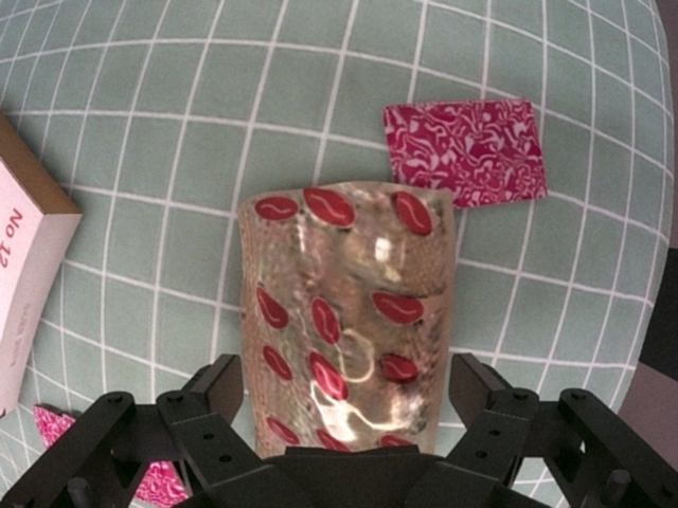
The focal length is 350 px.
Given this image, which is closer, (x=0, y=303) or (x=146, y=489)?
(x=0, y=303)

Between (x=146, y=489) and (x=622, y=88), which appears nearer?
(x=622, y=88)

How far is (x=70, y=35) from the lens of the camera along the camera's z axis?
15.8 centimetres

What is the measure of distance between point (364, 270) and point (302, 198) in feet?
0.12

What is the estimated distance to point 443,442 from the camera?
7.15 inches

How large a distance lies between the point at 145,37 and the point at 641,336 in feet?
1.25

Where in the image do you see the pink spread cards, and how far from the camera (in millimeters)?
(42,418), 179 millimeters

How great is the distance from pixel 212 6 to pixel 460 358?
223mm

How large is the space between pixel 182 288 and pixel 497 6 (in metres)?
0.24

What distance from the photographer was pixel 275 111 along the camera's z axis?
0.540 ft

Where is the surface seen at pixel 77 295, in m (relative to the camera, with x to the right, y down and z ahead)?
(-0.165, 0.026, 0.175)

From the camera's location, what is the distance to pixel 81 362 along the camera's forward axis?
0.588ft

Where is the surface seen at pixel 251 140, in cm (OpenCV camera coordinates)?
(-4.4, -5.8, 16.6)

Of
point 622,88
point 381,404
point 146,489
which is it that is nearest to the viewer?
point 381,404

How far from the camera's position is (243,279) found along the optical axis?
6.14 inches

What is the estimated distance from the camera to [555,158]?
0.537 ft

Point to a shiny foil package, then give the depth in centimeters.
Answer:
(320, 293), 13.4 centimeters

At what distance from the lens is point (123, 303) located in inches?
6.87

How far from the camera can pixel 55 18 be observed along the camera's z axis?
156mm

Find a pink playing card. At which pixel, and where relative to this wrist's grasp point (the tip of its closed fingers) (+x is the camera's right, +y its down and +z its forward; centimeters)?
(478, 169), offset (6.8, -9.2, 2.6)
